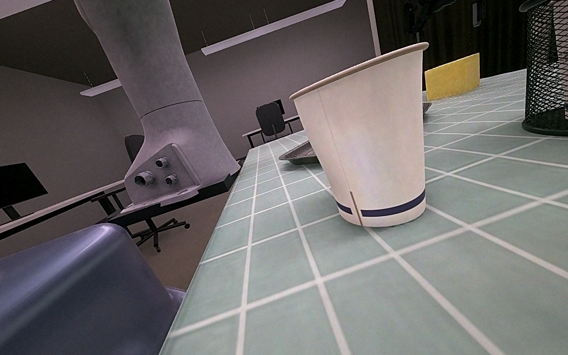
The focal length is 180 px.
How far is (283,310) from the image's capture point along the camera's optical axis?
8.1 centimetres

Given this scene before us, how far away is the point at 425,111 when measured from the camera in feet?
0.88

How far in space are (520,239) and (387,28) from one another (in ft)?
4.13

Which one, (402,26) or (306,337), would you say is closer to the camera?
(306,337)

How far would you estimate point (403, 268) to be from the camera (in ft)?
0.27

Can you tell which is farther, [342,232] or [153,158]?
[153,158]

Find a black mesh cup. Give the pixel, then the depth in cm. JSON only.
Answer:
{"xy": [566, 128], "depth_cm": 13.2}

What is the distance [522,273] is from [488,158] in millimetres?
110

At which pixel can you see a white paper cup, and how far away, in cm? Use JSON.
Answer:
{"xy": [371, 176], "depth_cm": 9.5}

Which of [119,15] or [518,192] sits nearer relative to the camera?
[518,192]

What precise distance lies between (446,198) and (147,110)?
0.37 metres

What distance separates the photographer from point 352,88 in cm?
7.8

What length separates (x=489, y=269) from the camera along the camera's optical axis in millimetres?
72

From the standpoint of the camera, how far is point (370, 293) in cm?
7.7

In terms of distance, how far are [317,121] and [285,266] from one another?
8.1cm

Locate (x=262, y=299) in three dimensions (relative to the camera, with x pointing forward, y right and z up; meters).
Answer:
(0.089, -0.010, -0.059)

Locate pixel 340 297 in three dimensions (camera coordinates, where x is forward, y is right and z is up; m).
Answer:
(0.079, 0.023, -0.051)

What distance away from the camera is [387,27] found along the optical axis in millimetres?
948

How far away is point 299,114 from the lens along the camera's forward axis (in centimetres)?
10.8
